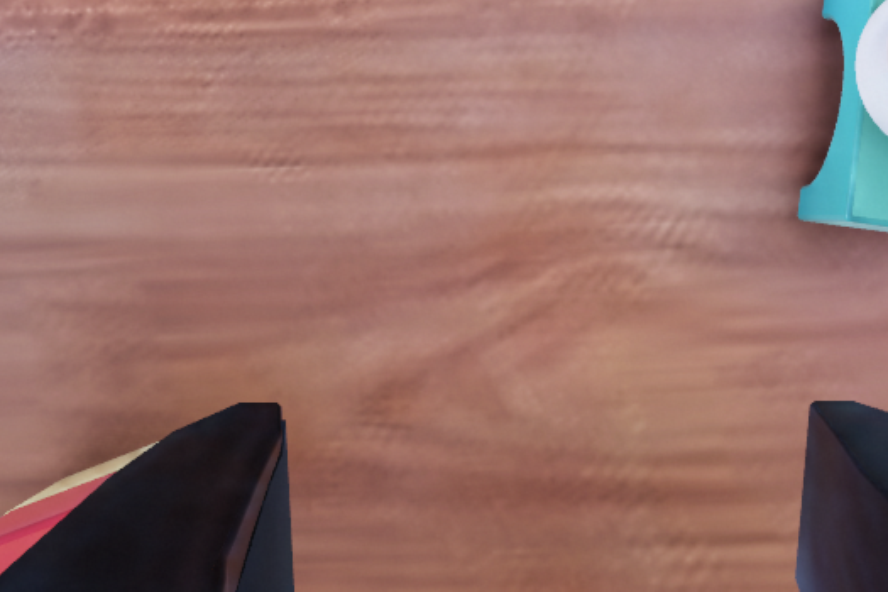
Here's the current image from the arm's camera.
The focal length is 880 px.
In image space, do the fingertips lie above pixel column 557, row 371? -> No.
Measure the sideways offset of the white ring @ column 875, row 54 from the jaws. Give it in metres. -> 0.073 right
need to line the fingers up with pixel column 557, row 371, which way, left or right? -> right
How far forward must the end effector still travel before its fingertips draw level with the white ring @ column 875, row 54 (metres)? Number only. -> 0.096
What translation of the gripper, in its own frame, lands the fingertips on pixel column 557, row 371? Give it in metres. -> 0.010 right, then 0.029 down, then 0.125 forward
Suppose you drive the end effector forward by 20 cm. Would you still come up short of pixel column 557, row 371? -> No.
